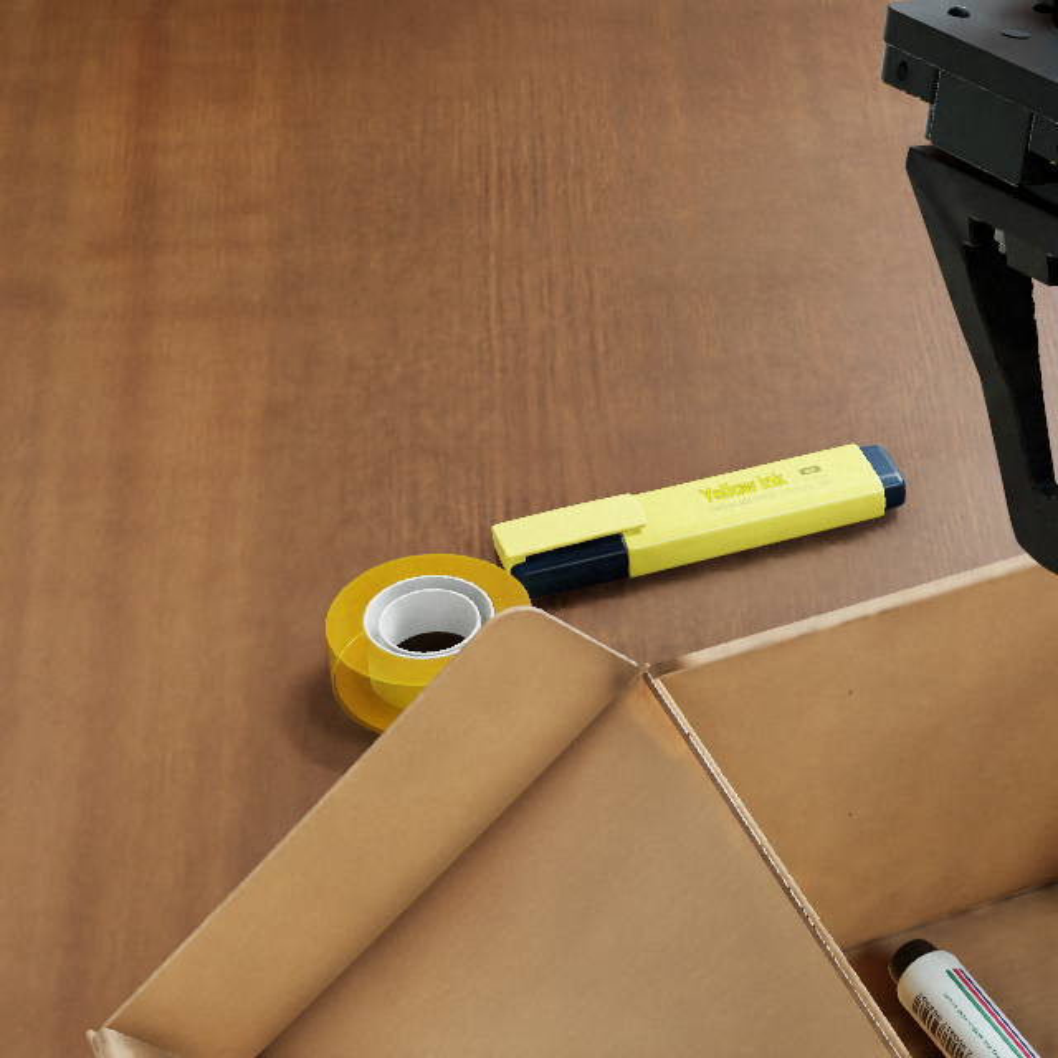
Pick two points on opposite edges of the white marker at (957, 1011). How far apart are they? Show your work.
Actual size ≈ 1.6 cm
Edges: (929, 1036), (983, 990)
Size in the image = √((983 − 929)² + (1036 − 990)²) = 71 px
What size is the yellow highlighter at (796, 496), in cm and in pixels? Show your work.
Actual size ≈ 8.1 cm
Edges: (623, 538), (900, 472)
Size in the image = √((900 − 623)² + (538 − 472)²) = 285 px
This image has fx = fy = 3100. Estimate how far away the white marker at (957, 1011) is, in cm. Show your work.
Depth = focal length × actual size ÷ size in the image = 3100 × 1.6 ÷ 71 = 69.9 cm
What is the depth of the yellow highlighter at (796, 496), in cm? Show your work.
Depth = focal length × actual size ÷ size in the image = 3100 × 8.1 ÷ 285 = 88.1 cm
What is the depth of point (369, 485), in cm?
89.3
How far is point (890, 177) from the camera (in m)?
1.010
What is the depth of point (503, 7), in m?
1.122
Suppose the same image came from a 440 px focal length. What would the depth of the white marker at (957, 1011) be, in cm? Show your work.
Depth = focal length × actual size ÷ size in the image = 440 × 1.6 ÷ 71 = 9.9 cm
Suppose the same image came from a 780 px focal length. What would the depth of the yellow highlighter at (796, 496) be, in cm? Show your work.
Depth = focal length × actual size ÷ size in the image = 780 × 8.1 ÷ 285 = 22.2 cm
